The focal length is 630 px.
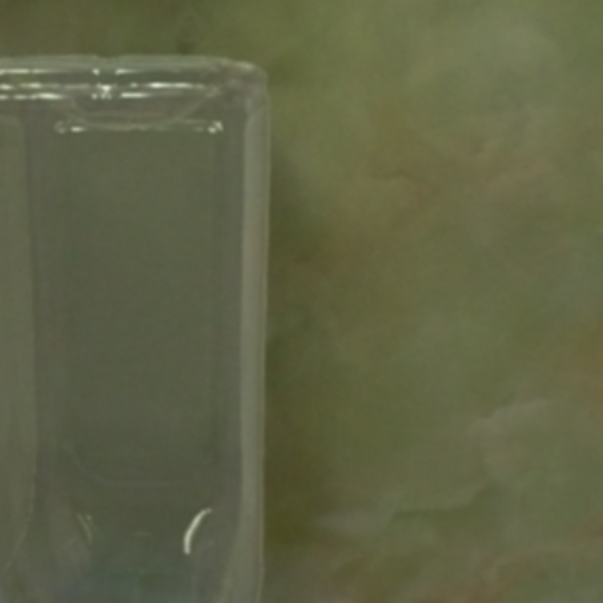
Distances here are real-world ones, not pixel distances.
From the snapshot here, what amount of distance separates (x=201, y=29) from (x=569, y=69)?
0.087m

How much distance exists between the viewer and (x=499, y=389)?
17.3 centimetres

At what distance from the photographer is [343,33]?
0.481 feet

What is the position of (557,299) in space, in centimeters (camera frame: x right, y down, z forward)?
(6.1, -0.1, 17.0)

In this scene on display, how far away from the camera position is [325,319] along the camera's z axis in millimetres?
161

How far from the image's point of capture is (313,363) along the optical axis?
0.534 feet

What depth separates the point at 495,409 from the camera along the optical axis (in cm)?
17.4

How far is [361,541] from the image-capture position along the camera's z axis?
0.176m

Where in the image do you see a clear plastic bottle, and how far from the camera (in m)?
(151, 155), 0.093 m

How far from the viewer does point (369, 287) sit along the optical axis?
0.161m

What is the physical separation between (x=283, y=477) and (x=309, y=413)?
1.8 cm

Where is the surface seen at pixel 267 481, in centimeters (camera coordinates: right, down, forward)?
(-1.0, 4.6, 16.8)

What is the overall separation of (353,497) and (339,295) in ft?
0.176

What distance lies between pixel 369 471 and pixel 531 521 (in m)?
0.045

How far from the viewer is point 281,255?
0.155m
